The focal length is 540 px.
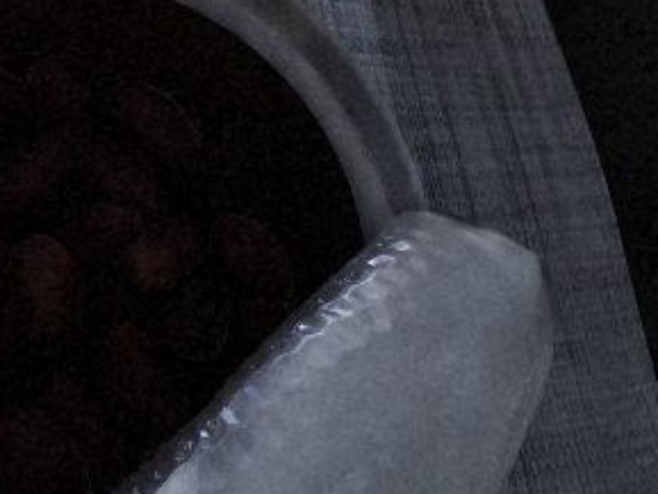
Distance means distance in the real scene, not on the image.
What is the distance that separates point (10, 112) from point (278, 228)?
5.4 centimetres

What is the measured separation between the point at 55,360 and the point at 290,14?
0.06m

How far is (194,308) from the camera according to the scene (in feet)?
0.26

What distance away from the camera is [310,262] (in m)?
0.10

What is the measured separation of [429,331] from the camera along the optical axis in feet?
0.21

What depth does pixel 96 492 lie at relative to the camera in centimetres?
7.2

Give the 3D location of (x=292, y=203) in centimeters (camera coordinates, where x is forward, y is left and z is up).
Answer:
(10.1, 0.8, 0.8)

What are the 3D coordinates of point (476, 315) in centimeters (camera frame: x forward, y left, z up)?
(7.0, -1.4, -0.7)

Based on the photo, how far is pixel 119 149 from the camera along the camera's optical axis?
80 mm

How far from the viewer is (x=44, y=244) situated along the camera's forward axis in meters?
0.07

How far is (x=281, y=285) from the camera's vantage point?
0.09m

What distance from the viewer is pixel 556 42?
0.22 metres

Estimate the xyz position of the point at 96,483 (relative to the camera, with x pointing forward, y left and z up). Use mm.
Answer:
(71, 32, -33)

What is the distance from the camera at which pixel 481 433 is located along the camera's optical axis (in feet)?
0.22
